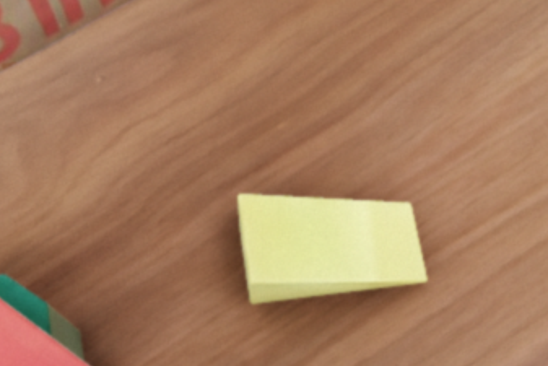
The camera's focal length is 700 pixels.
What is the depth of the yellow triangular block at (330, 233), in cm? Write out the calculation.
Physical size ≈ 3.1 cm
Edges: (326, 198), (338, 292)
Apparent size = √((338 - 326)² + (292 - 198)²) = 95 px
Distance from the camera = focal length · physical size / apparent size = 700 · 3.1 / 95 = 22.8 cm
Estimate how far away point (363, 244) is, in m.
0.230
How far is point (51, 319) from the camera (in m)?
0.197
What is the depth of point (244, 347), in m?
0.231
